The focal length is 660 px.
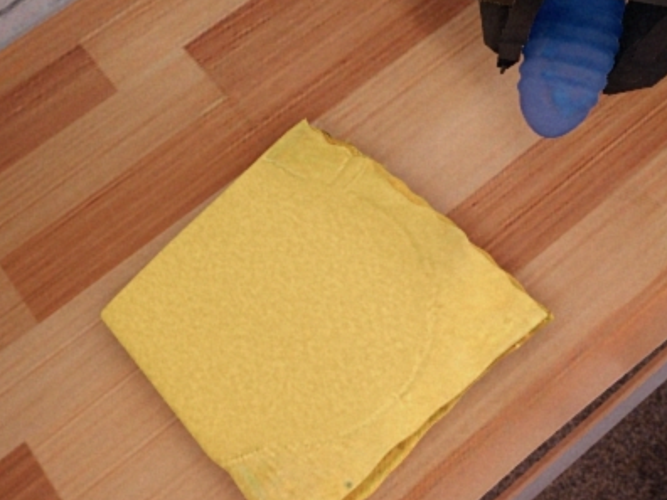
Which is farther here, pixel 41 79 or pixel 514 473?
pixel 514 473

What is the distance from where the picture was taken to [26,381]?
215mm

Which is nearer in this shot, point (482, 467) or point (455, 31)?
point (482, 467)

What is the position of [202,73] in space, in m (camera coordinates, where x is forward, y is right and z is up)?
(0.252, -0.051, 0.068)

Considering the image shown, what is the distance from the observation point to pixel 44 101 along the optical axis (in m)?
0.25

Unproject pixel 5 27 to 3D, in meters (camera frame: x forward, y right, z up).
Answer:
(0.252, -0.128, 0.087)

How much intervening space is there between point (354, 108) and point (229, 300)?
0.283 feet

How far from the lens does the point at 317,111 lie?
245 millimetres

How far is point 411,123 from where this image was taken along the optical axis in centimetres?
24.3

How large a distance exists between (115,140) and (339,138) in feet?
0.28

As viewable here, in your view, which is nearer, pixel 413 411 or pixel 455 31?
pixel 413 411

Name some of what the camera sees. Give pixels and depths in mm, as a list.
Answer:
- yellow cloth (298, 389): 207 mm

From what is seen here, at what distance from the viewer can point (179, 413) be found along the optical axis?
0.20 meters

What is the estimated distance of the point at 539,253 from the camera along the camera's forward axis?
0.23m

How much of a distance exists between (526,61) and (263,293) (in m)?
0.11

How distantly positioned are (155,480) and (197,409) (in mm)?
26

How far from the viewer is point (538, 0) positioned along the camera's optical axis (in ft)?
0.53

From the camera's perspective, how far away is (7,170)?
0.24 metres
